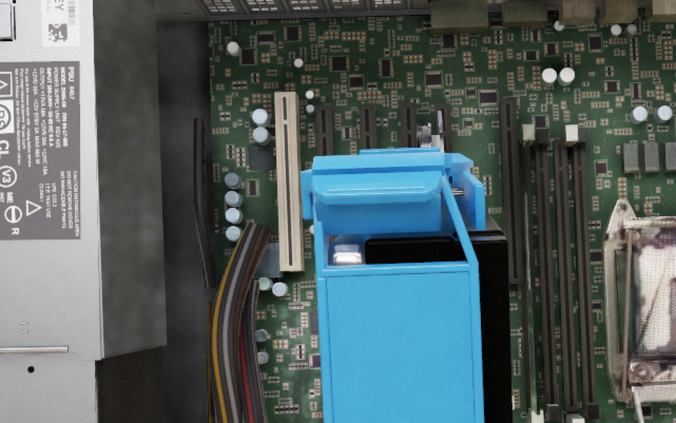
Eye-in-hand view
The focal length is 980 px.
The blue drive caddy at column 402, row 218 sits 12.3 cm from the camera.
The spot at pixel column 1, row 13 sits 36.4 cm from the camera.
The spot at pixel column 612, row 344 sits 47.3 cm from the camera.
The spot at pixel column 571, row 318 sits 47.6 cm from the camera.
